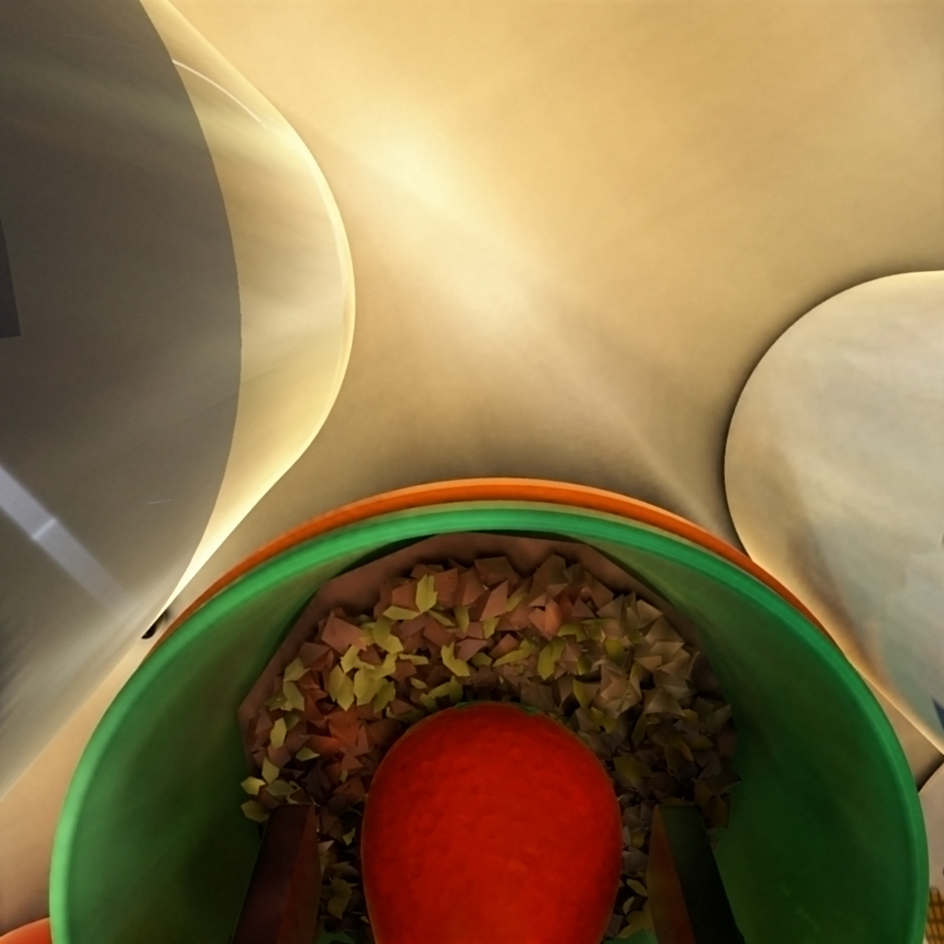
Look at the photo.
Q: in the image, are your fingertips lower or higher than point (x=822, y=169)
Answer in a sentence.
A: In the image, the fingertips appear lower than point (x=822, y=169).
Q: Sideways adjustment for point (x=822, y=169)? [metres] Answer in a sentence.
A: Lining my fingers up with point (x=822, y=169) takes a sideways move of 0.063 metres to the right.
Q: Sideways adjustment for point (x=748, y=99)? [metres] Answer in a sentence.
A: Lining my fingers up with point (x=748, y=99) takes a sideways move of 0.048 metres to the right.
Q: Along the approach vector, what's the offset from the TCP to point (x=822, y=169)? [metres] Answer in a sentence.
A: The fingertips would draw level with point (x=822, y=169) after a forward move of 0.062 metres.
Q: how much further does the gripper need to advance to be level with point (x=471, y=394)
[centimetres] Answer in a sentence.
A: The remaining forward travel before the fingers are even with point (x=471, y=394) is 5.3 centimetres.
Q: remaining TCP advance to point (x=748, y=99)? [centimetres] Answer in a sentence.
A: The gripper's remaining advance to be level with point (x=748, y=99) is 6.5 centimetres.
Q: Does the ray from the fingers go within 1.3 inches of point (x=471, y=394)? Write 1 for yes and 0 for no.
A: 0
